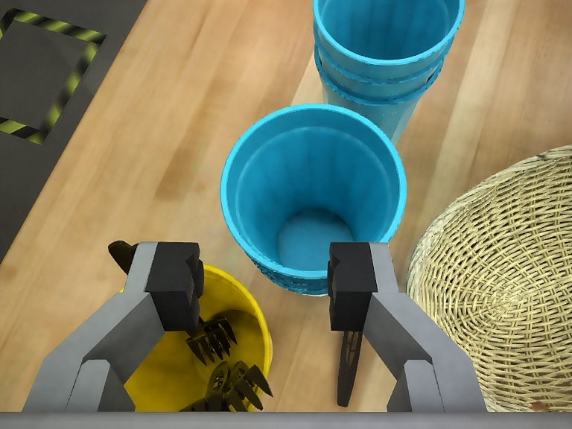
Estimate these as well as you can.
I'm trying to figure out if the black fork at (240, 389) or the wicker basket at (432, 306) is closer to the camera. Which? the black fork
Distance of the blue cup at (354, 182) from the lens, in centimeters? 23.4 centimeters
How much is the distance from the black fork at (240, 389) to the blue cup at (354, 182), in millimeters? 117 millimeters
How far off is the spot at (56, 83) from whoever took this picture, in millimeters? 1601 millimeters
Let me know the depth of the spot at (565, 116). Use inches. 14.1 inches
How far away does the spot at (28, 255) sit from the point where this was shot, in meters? 0.362 meters
